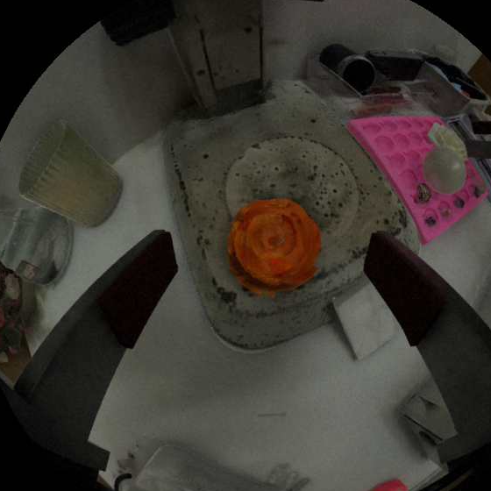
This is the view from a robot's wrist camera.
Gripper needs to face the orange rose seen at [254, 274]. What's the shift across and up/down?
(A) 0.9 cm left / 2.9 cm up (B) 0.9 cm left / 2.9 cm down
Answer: B
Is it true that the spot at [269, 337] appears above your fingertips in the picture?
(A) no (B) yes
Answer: A
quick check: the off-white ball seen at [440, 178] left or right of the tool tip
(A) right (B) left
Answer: A
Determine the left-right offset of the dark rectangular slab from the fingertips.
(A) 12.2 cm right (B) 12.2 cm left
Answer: A
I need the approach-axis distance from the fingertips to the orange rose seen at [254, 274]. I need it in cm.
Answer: 2.8 cm.
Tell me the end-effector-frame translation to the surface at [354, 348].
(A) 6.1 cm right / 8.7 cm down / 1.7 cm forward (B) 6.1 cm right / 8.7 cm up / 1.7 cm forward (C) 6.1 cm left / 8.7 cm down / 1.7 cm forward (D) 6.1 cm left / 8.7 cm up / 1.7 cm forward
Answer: A
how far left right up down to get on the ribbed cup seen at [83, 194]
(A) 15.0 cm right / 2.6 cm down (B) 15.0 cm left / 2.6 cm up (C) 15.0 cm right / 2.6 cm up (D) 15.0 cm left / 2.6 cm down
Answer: B
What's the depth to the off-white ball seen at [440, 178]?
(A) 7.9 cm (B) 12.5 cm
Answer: B
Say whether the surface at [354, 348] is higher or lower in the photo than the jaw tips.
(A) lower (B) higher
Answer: A
